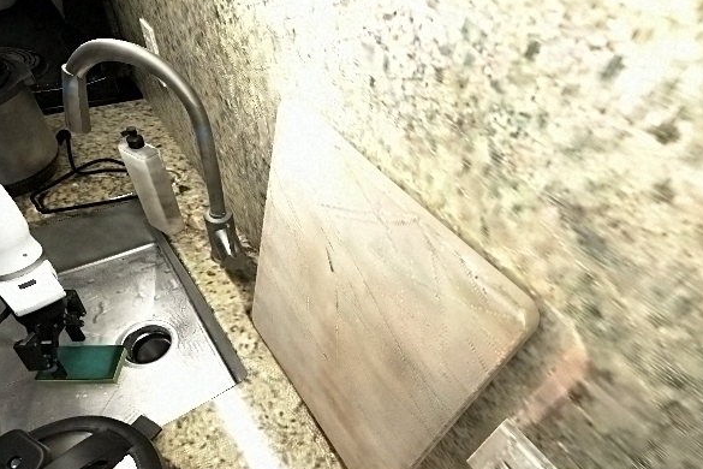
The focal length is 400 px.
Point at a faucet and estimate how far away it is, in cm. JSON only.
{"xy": [231, 244], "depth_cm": 64.4}
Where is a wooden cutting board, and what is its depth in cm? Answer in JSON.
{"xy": [374, 333], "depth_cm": 41.6}
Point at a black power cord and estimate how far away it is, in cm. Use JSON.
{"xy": [66, 136], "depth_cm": 89.6}
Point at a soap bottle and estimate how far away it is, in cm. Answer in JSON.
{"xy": [158, 214], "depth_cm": 74.6}
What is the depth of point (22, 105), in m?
0.731
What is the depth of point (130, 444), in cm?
49.2
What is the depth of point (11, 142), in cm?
72.8
